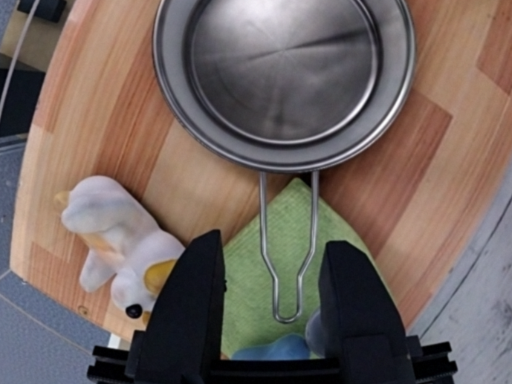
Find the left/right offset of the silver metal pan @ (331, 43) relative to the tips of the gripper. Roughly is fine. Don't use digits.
right: three centimetres
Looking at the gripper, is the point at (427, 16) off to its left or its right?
right
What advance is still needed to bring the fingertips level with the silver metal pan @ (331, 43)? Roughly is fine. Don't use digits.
seven centimetres
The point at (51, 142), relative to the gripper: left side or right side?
left
